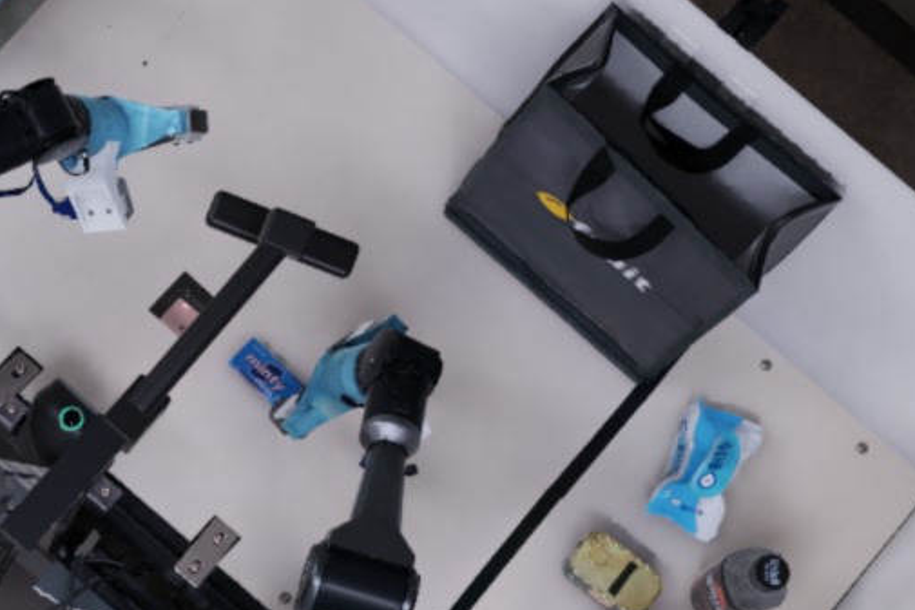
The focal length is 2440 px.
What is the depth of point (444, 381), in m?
2.662
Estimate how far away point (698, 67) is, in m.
2.349
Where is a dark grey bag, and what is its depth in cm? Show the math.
Pixel: (600, 143)
Endpoints: (523, 102), (748, 298)
Apparent size = √((748 − 523)² + (298 − 102)²) = 298 px
True size ≈ 28.6 cm
Depth = focal length × true size / apparent size = 2440 × 28.6 / 298 = 234.2 cm
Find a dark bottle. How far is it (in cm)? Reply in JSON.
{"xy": [732, 594], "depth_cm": 252.8}
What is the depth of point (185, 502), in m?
2.614
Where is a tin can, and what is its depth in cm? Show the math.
Pixel: (604, 556)
Endpoints: (575, 546), (650, 606)
Apparent size = √((650 − 575)² + (606 − 546)²) = 96 px
True size ≈ 10.1 cm
Depth = focal length × true size / apparent size = 2440 × 10.1 / 96 = 256.7 cm
